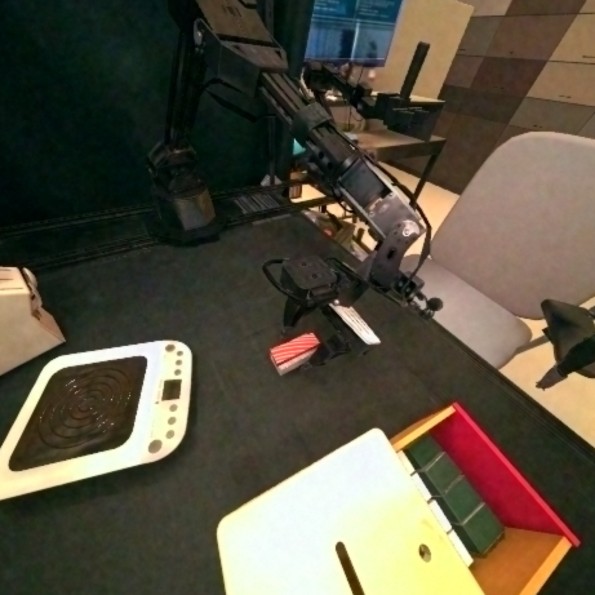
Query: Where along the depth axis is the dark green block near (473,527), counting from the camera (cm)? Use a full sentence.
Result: The distance between the lens and the dark green block near (473,527) is 19.5 cm.
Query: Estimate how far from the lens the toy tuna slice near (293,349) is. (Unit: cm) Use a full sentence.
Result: In this image, the depth of the toy tuna slice near (293,349) is roughly 32.8 cm.
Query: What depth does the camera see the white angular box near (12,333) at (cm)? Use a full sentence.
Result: The distance between the lens and the white angular box near (12,333) is 28.6 cm.
